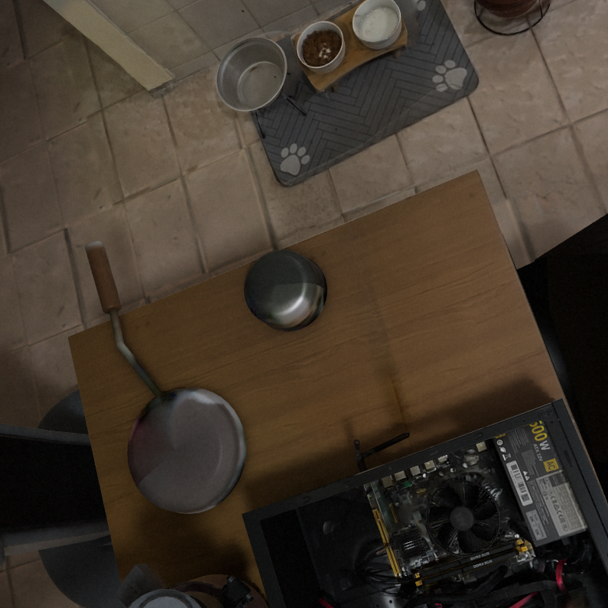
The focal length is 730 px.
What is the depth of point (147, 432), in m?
1.128
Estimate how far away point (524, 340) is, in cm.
102.9
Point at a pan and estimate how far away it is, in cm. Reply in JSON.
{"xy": [187, 443], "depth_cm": 110.6}
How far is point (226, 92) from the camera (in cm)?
192.1
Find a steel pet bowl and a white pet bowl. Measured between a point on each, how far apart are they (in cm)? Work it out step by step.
Steel pet bowl: pixel (260, 58), depth ≈ 194.0 cm
White pet bowl: pixel (371, 15), depth ≈ 191.7 cm
Difference across the image ≈ 31.1 cm
Depth difference = 194.0 − 191.7 = 2.3 cm
Total distance = √(difference across the image² + depth difference²) = √(31.1² + 2.3²) = 31.2 cm
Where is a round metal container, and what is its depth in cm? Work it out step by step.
Pixel: (286, 303)
Edge pixels: (248, 272), (322, 309)
Size in pixels = √((322 − 248)² + (309 − 272)²) = 83 px
Actual size ≈ 12.5 cm
Depth = focal length × actual size ÷ size in pixels = 730 × 12.5 ÷ 83 = 109.9 cm
